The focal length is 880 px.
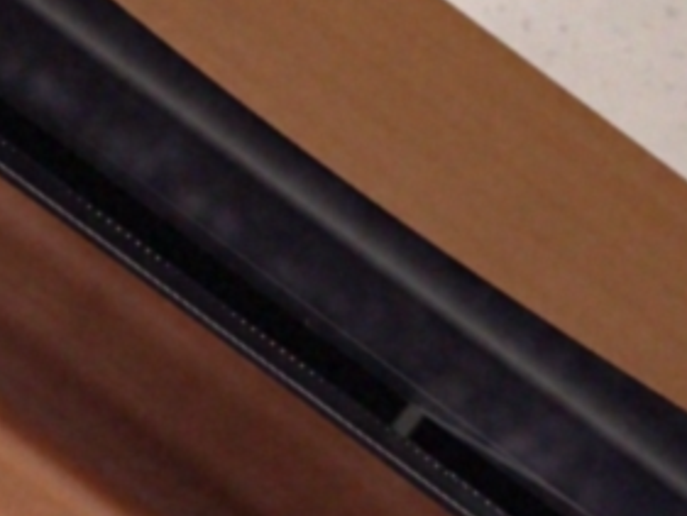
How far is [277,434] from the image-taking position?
4.59 inches

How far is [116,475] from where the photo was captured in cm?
11.3

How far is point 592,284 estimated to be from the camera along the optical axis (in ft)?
0.404

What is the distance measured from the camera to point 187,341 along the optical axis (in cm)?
11.5

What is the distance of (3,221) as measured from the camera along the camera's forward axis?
0.368 ft

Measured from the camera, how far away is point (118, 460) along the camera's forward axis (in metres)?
0.113

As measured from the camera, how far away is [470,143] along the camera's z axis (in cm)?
12.1

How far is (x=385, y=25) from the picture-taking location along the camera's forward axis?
120mm

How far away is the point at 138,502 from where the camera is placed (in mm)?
113
